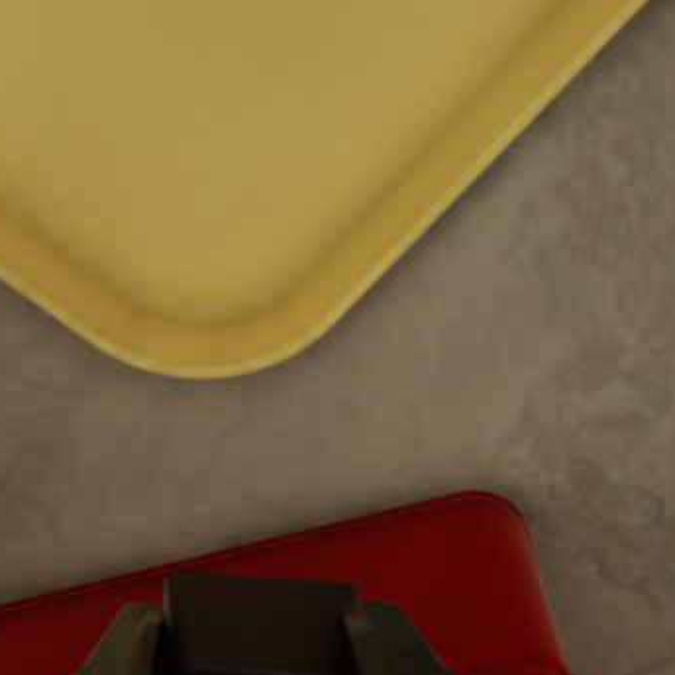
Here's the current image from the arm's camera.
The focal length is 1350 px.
Camera-to-spot at pixel [236, 615] range? Use a full sentence.
Relative to the camera, the spot at pixel [236, 615] sits at a depth of 178 mm.
Work out how far the spot at pixel [399, 30] is from the camera's viewpoint. Use a full sentence.
The spot at pixel [399, 30] lies at roughly 257 mm from the camera.
Which is closer to where the photo was taken from, the spot at pixel [467, 134] or the spot at pixel [256, 632]? Use a full sentence.
Out of the spot at pixel [467, 134] and the spot at pixel [256, 632], closest to the camera is the spot at pixel [256, 632].
Guess how far the spot at pixel [258, 103] is from the lens. Use a full sentence.
The spot at pixel [258, 103] has a depth from the camera of 262 mm.
Depth estimate for the spot at pixel [203, 205], please. Use a full sentence.
From the viewpoint of this photo, the spot at pixel [203, 205] is 271 mm away.
What is the Euclidean distance between the spot at pixel [61, 144] and the spot at pixel [236, 615]? Use a full sentence.
The spot at pixel [61, 144] and the spot at pixel [236, 615] sit about 121 mm from each other.
What is the distance between the camera and the spot at pixel [61, 144]? Use a full sentence.
From the viewpoint of this photo, the spot at pixel [61, 144] is 263 mm away.
